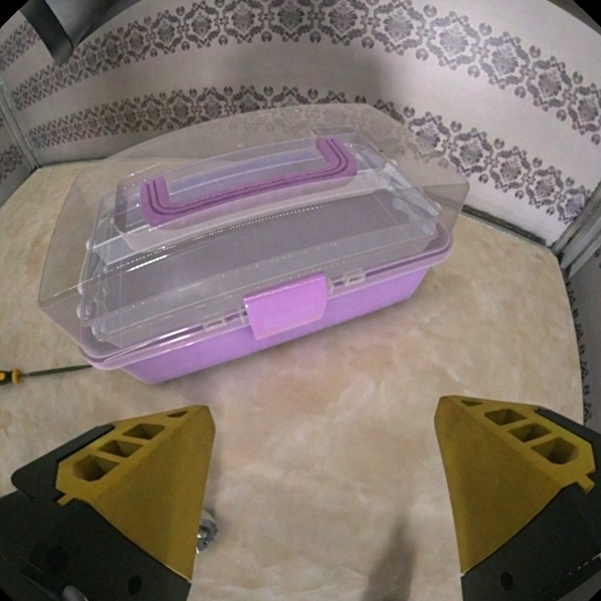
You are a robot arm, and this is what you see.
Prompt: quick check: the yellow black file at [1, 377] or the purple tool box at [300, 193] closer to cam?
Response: The purple tool box

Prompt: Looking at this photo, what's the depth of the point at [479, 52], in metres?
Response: 0.173 meters

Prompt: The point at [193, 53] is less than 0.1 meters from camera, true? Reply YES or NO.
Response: NO

